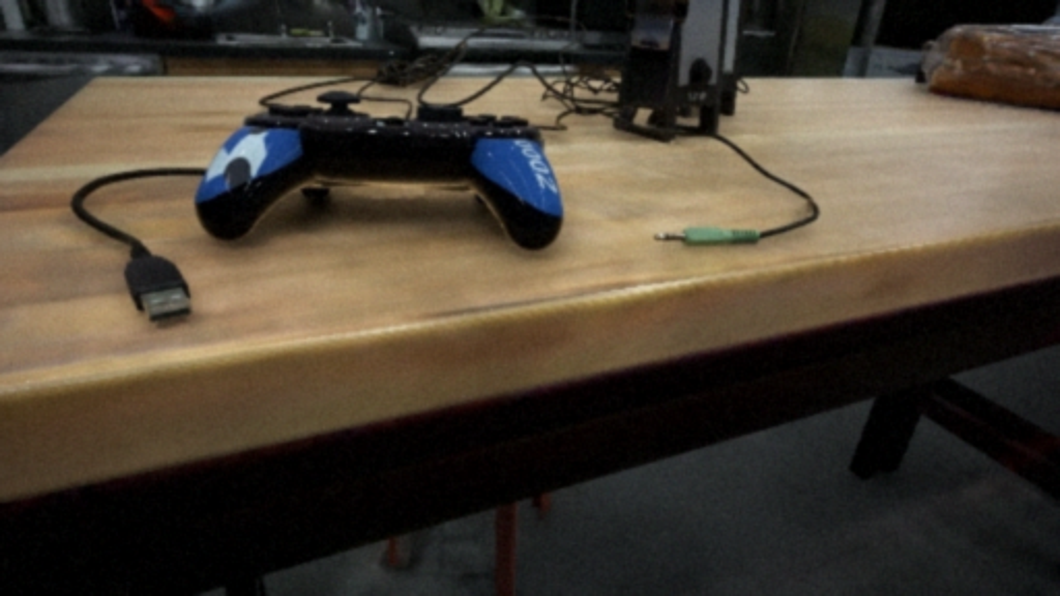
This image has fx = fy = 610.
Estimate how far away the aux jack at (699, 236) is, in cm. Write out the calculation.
Actual size ≈ 5.1 cm
Endpoints: (654, 236), (759, 236)
Size in pixels = 759 - 654 = 105 px
Distance from the camera = focal length × actual size / size in pixels = 610 × 5.1 / 105 = 29.6 cm
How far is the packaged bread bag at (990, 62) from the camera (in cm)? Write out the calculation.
Actual size ≈ 10.3 cm
Endpoints: (990, 24), (990, 102)
Size in pixels = 102 - 24 = 78 px
Distance from the camera = focal length × actual size / size in pixels = 610 × 10.3 / 78 = 80.6 cm
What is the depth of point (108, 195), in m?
0.302
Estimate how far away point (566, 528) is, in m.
1.380
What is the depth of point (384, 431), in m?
0.242
